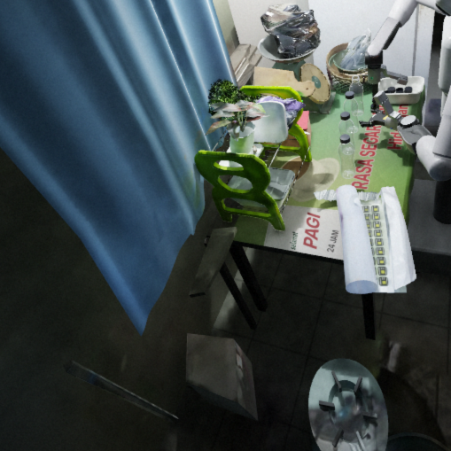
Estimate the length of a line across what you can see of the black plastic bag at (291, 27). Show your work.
Physical size ≈ 21.7 cm
Edge pixels: (272, 35), (315, 19)
Size in pixels = sqrt((315 - 272)^2 + (35 - 19)^2) = 46 px
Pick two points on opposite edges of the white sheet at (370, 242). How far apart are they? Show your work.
Physical size ≈ 40.6 cm
Edge pixels: (352, 186), (387, 292)
Size in pixels = sqrt((387 - 352)^2 + (292 - 186)^2) = 112 px
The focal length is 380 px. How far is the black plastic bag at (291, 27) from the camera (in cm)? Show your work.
Depth = focal length * physical size / size in pixels = 380 * 21.7 / 46 = 179.3 cm
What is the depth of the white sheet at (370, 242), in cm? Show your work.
Depth = focal length * physical size / size in pixels = 380 * 40.6 / 112 = 137.8 cm
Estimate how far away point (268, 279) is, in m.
2.192
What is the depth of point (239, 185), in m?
1.522
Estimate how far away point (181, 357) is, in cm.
180.4
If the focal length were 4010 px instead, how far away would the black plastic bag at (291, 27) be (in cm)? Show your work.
Depth = focal length * physical size / size in pixels = 4010 * 21.7 / 46 = 1891.7 cm
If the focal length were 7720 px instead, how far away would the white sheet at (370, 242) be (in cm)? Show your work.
Depth = focal length * physical size / size in pixels = 7720 * 40.6 / 112 = 2798.5 cm
